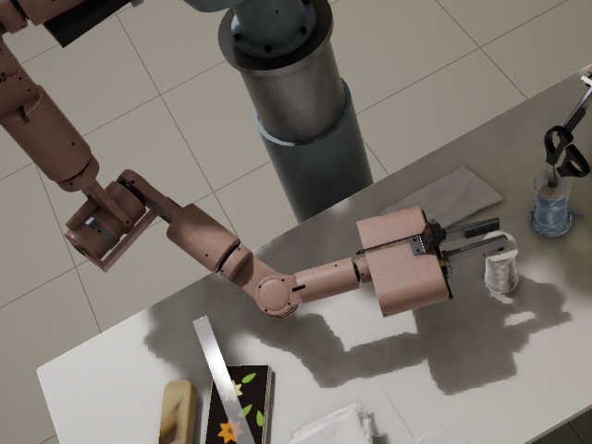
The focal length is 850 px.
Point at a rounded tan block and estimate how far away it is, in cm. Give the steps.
Location: (186, 400)
Edge pixels: (162, 411), (195, 414)
Size in pixels = √((195 - 162)² + (414 - 411)²) = 33 px
Real size ≈ 5.1 cm
Distance = focal length · real size / size in pixels = 850 · 5.1 / 33 = 131.4 cm
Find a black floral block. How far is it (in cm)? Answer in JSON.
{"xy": [243, 382], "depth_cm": 130.2}
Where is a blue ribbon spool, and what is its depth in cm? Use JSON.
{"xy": [552, 222], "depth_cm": 131.1}
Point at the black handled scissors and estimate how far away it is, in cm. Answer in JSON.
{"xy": [579, 158], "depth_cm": 114.1}
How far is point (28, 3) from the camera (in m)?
1.058
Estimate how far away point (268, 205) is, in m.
2.397
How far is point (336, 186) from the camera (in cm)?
156.9
